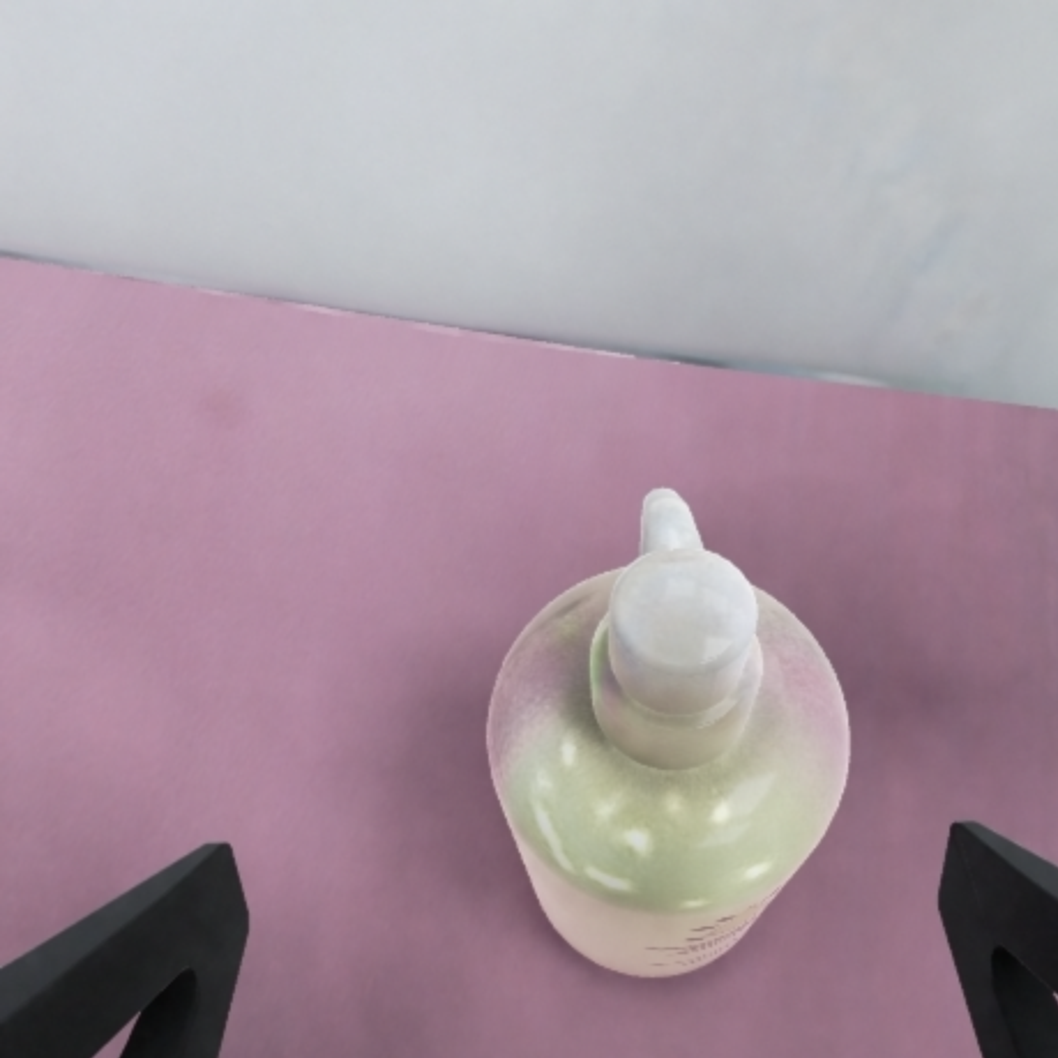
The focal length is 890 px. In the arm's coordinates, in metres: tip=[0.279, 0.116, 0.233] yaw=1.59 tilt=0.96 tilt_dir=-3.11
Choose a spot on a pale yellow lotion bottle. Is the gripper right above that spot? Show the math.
Pale yellow lotion bottle: pixel (671, 771)
Where the gripper would land: (605, 1001)
Offset right in the image ~ 0.015 m
Offset up in the image ~ 0.031 m
Image right, in the arm's axes = (cos(yaw), sin(yaw)) = (cos(1.59), sin(1.59)) = (-0.019, 1.000)
Image up, in the arm's axes = (-sin(yaw), cos(yaw)) = (-1.000, -0.019)
Move = offset right * image right + offset up * image up = 0.015 * (-0.019, 1.000) + 0.031 * (-1.000, -0.019) = (-0.031, 0.014) m
New position = tip + move = (0.279, 0.116) + (-0.031, 0.014) = (0.248, 0.130) m
Length of the move = sqrt((-0.031)**2 + 0.014**2) = 0.034 m
Lined up (within 0.02 m)? 0.034 >= 0.02, so no
